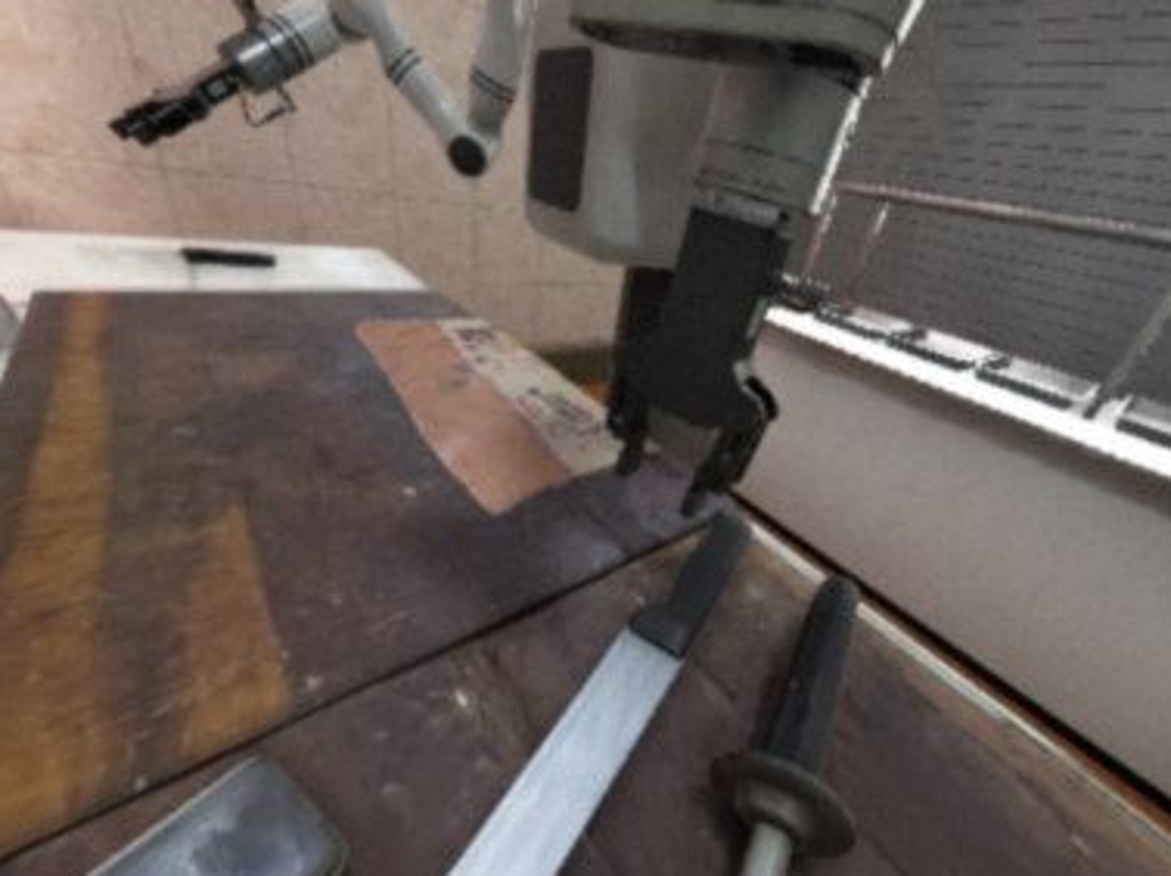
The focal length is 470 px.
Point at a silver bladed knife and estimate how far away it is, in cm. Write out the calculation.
Location: (619, 697)
Opposite edges: (577, 694), (639, 738)
Size in the image = sqrt((639 - 577)^2 + (738 - 694)^2) = 76 px
Actual size ≈ 3.2 cm
Depth = focal length * actual size / size in the image = 470 * 3.2 / 76 = 19.8 cm
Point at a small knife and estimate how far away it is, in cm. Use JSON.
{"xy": [256, 256], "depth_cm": 77.3}
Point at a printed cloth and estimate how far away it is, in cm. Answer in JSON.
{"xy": [495, 408], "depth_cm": 42.7}
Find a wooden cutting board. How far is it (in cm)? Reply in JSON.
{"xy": [222, 579], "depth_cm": 23.3}
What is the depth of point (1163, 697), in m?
1.126
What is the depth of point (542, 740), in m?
0.196
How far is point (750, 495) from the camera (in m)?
1.944
